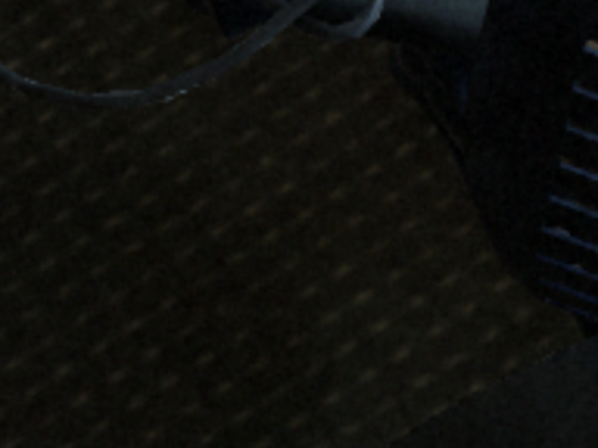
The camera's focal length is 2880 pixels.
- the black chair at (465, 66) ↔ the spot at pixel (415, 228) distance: 69 cm
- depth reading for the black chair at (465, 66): 111 cm
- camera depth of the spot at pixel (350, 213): 181 cm
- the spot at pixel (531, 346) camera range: 175 cm
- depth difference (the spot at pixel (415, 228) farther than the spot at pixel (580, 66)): 80 cm
